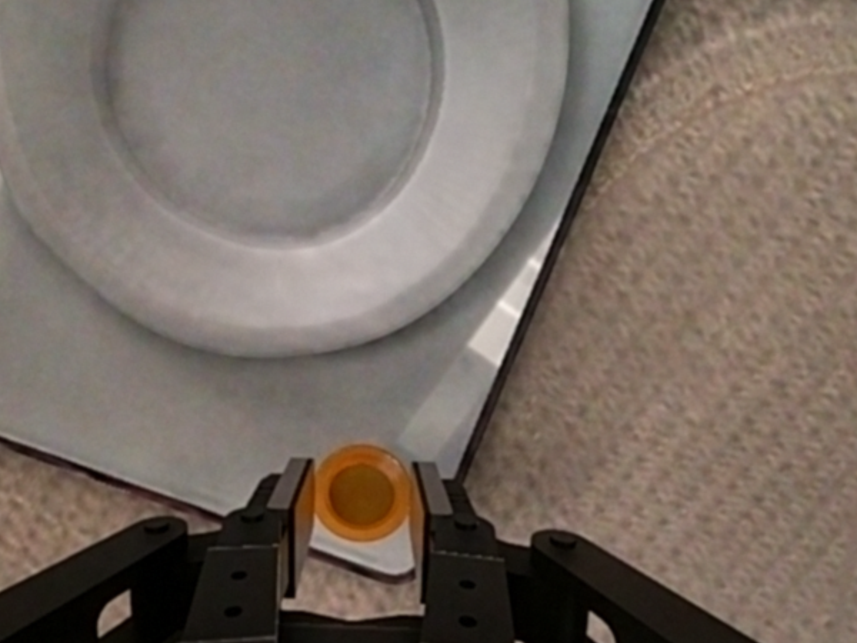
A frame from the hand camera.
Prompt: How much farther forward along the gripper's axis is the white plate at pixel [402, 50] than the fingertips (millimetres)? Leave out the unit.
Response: 43

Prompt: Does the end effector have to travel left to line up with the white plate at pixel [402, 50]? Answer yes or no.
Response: no

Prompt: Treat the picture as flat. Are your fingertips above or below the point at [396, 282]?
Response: below

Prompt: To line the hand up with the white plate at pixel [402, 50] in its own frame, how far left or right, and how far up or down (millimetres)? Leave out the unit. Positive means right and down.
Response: [12, -135]

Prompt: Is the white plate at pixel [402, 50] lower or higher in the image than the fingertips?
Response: higher

